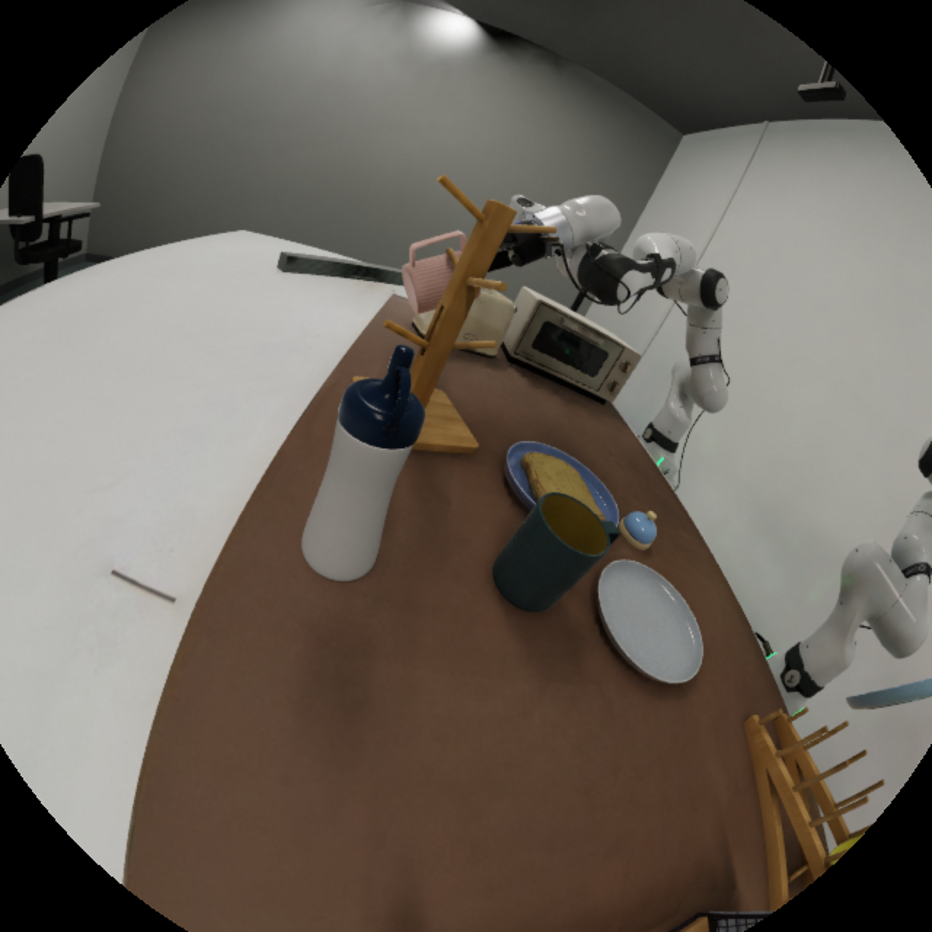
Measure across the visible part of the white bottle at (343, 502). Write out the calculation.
Real size ≈ 5.4 cm
Opposite edges: (317, 494), (385, 515)
Size in pixels = √((385 - 317)² + (515 - 494)²) = 71 px
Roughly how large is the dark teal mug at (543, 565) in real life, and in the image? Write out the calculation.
Real size ≈ 12.4 cm
Opposite edges: (514, 606), (587, 506)
Size in pixels = √((587 - 514)² + (606 - 506)²) = 124 px
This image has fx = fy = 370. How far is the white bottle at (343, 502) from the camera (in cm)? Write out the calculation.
Depth = focal length × real size / size in pixels = 370 × 5.4 / 71 = 28.1 cm
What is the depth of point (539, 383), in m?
0.97
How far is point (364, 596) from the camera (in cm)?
29.5
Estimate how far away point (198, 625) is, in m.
0.21
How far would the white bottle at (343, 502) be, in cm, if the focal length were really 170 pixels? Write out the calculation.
Depth = focal length × real size / size in pixels = 170 × 5.4 / 71 = 12.9 cm
